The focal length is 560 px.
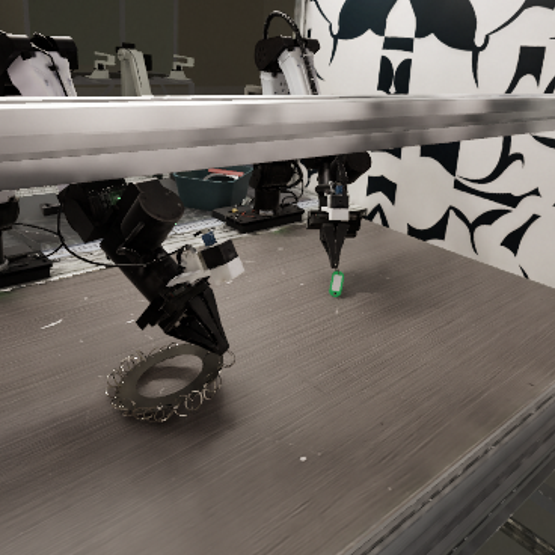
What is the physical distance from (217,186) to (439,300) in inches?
24.56

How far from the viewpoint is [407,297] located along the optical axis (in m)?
1.039

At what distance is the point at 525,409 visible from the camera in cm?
76.4

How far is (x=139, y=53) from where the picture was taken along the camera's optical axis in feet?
5.783

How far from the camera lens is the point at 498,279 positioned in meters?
1.132

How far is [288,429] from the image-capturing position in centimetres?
70.2

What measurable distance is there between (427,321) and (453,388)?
185mm

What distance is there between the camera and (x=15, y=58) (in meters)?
0.721

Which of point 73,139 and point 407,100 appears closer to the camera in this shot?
point 73,139

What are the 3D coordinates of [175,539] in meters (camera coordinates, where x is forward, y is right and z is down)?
(0.561, -0.091, 0.237)

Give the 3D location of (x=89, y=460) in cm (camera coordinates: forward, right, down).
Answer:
(64.7, -19.8, 19.2)

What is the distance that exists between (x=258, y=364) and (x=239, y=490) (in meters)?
0.231

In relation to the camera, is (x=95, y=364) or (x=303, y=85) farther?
(x=303, y=85)

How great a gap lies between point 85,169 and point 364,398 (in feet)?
1.983

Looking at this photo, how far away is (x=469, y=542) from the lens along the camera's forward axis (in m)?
0.691

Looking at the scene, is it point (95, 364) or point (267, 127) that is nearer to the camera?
point (267, 127)

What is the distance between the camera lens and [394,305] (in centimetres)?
100.9
